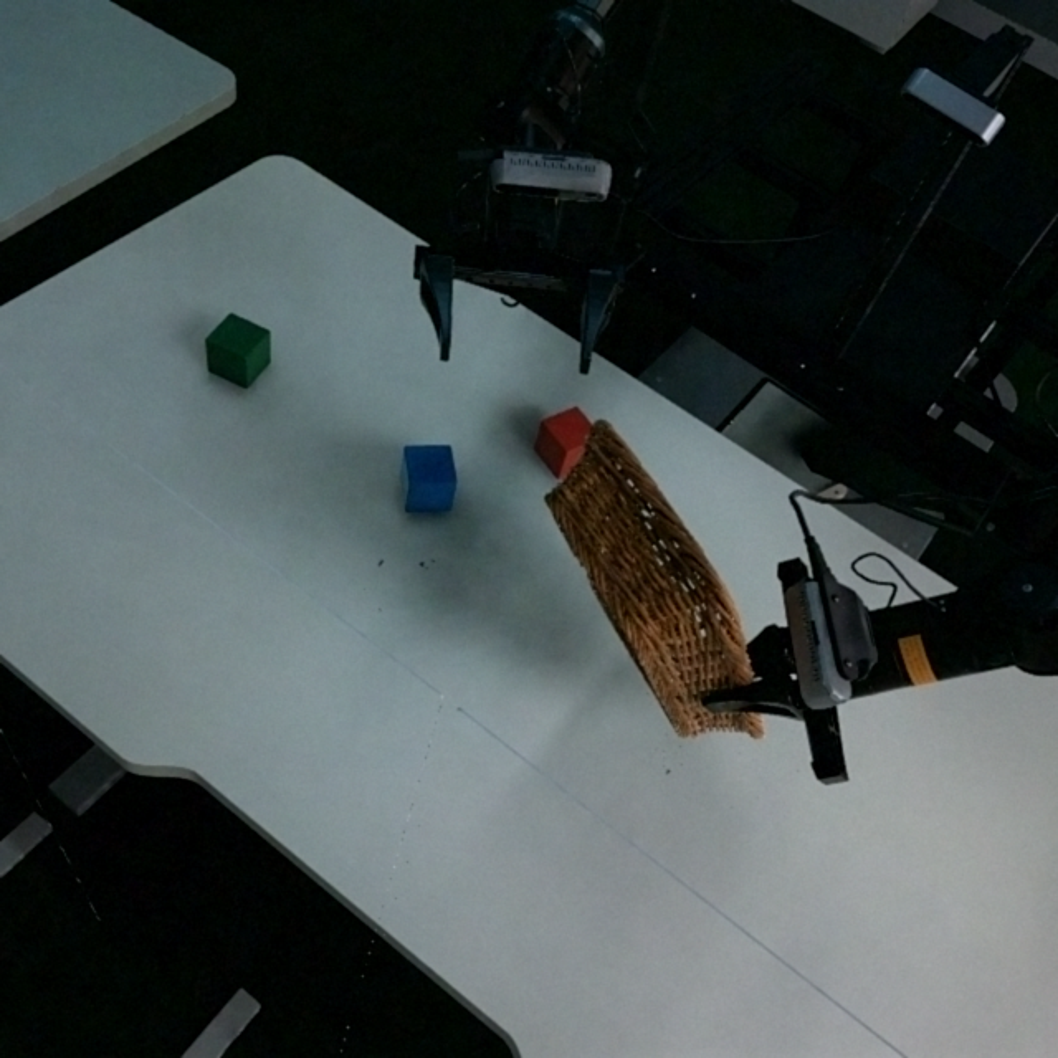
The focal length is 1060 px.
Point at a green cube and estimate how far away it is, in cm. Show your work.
Location: (235, 341)
Opposite edges: (208, 336), (269, 365)
Size in pixels = √((269 - 208)² + (365 - 336)²) = 68 px
Physical size ≈ 7.6 cm
Depth = focal length · physical size / size in pixels = 1060 · 7.6 / 68 = 118.5 cm
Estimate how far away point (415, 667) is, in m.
0.986
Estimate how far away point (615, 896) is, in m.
0.897
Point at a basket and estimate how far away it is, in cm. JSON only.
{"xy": [607, 490], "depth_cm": 73.9}
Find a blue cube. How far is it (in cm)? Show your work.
Location: (419, 483)
Opposite edges: (428, 445), (428, 512)
Size in pixels = 512 - 445 = 67 px
Physical size ≈ 6.9 cm
Depth = focal length · physical size / size in pixels = 1060 · 6.9 / 67 = 109.2 cm
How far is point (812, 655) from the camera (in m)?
0.669
